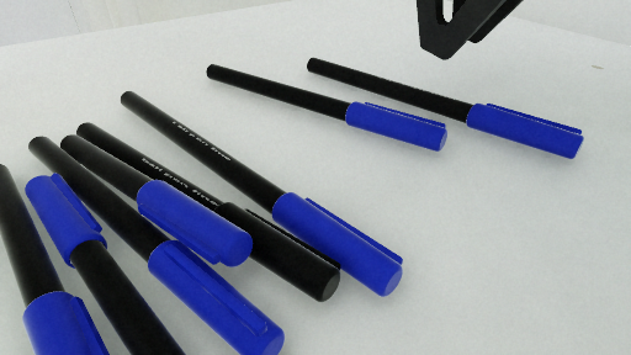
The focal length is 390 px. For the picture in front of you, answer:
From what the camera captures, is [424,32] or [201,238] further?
[424,32]

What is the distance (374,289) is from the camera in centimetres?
10.6

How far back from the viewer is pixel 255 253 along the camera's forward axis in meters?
0.114

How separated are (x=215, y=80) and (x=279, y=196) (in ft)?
0.426

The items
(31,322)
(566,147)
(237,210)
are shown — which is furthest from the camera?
(566,147)

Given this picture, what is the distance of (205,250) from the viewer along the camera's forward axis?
0.344 ft

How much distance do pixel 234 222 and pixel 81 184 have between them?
0.063 meters

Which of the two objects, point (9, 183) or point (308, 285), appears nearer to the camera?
point (308, 285)

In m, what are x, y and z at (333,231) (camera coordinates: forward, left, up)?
(0.116, -0.005, -0.016)

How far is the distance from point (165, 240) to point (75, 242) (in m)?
0.026

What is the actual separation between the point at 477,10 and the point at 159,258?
0.140 m

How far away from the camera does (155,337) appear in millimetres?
92

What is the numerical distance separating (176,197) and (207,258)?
0.026 metres

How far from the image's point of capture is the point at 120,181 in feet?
0.449

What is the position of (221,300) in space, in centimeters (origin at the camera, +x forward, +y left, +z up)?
(9.5, 2.3, -3.0)

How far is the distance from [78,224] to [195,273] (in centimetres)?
4.6

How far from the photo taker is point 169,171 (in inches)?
5.70

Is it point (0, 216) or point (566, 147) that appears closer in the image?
point (0, 216)

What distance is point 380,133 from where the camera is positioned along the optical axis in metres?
0.177

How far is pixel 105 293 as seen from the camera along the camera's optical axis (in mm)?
102

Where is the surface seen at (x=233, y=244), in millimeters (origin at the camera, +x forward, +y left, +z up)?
(104, 22, -18)

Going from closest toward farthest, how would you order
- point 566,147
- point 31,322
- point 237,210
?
point 31,322
point 237,210
point 566,147

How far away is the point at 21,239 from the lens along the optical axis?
0.385 feet
